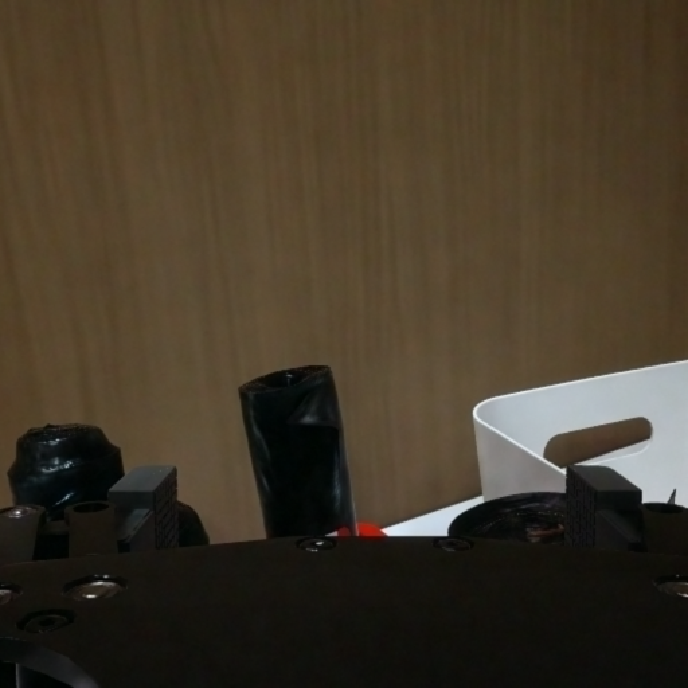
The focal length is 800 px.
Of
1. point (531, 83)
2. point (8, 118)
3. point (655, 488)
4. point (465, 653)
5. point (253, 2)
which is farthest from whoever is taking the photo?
point (531, 83)

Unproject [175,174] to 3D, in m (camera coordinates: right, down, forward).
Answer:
(-0.095, -0.096, 0.450)

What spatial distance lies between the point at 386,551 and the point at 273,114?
0.415 meters

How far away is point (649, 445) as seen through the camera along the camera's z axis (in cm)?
50.0

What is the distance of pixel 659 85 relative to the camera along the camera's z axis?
62.5 cm

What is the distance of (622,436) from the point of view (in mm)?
681

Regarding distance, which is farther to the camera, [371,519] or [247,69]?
[371,519]

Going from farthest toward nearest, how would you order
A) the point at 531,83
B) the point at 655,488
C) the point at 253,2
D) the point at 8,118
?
the point at 531,83 → the point at 655,488 → the point at 253,2 → the point at 8,118

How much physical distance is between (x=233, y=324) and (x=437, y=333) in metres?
0.155

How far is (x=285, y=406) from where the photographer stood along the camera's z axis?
34.1cm

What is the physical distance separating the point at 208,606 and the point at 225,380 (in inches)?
16.40

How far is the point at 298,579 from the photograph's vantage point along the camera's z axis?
83 mm

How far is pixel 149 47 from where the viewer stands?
0.430 metres

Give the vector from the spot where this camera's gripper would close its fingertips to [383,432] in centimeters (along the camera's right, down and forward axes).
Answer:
(2.3, 3.0, 40.8)

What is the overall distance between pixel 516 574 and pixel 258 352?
41.8 cm

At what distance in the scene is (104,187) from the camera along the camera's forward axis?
43.2 cm

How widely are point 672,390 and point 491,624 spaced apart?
0.468m

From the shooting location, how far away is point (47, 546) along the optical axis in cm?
11.8

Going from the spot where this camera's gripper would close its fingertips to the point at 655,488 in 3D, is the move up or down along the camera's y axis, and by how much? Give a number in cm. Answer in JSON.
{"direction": "down", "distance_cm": 6.0}

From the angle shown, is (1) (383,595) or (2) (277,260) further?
(2) (277,260)

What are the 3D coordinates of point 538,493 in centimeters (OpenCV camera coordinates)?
(5.6, 4.3, 23.1)

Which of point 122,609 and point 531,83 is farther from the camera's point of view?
point 531,83

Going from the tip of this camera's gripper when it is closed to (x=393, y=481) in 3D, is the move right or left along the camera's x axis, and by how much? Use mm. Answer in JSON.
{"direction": "right", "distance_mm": 30}

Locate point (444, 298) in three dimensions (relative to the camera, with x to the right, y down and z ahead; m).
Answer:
(0.070, -0.032, 0.560)

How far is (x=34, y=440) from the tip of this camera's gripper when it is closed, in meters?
0.188

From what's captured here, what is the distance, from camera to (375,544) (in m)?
0.094
